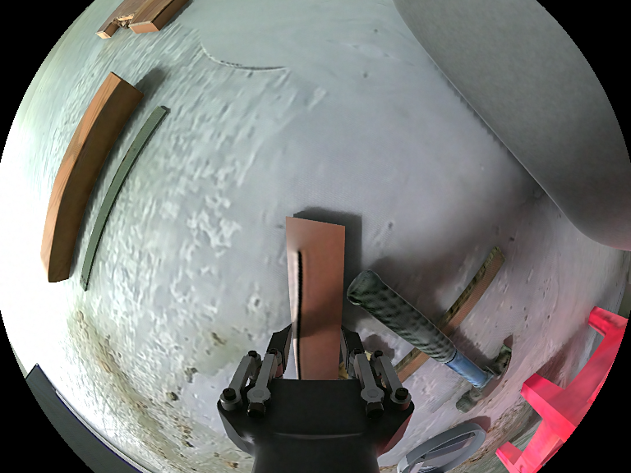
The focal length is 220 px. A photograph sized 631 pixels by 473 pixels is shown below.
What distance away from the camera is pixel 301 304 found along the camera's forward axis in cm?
17.5

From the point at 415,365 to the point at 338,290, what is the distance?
0.132 m

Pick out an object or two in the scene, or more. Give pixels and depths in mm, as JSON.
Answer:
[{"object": "green thin strip", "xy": [83, 282], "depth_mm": 193}, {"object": "long brown wooden block", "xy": [117, 93], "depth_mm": 140}, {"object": "reddish-brown batten", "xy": [319, 276], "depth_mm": 173}, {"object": "brown thin wood strip", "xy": [456, 319], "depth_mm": 191}]

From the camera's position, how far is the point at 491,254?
188mm

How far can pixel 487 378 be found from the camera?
0.596 feet

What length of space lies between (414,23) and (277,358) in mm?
270

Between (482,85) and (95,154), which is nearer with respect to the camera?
(482,85)

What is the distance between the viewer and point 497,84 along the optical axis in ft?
0.292

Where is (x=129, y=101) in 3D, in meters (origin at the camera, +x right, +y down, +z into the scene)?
(-0.220, -0.160, 0.163)

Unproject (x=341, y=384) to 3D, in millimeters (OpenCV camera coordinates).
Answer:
(13, 77, 98)

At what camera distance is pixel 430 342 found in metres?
0.169

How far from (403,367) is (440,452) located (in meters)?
0.248

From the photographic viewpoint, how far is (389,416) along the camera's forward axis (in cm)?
7.2

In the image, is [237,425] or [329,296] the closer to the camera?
[237,425]

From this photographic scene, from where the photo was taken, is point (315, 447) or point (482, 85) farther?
point (482, 85)

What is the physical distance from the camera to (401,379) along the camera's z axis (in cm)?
19.7

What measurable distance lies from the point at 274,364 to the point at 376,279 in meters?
0.097

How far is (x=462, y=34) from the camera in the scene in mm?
79
